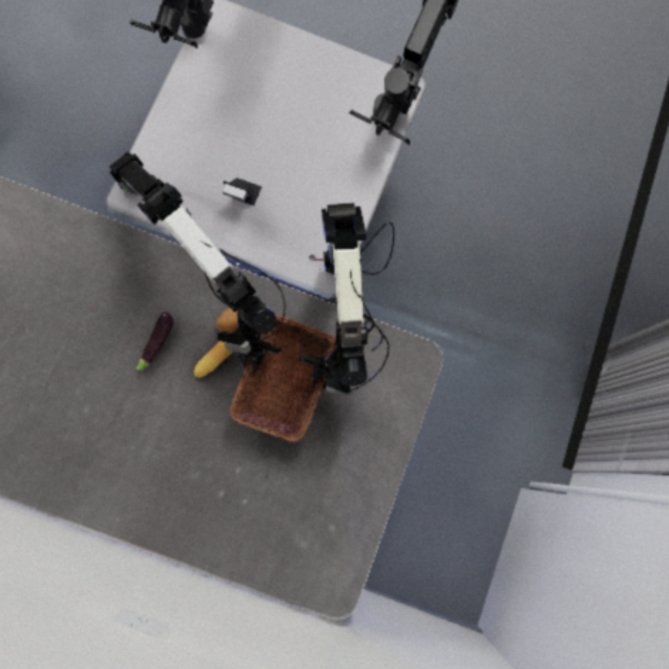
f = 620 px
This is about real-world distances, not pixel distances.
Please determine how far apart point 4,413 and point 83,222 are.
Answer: ~0.54 metres.
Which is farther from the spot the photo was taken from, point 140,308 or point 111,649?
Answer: Point 140,308.
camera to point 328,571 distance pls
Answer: ~1.56 metres.
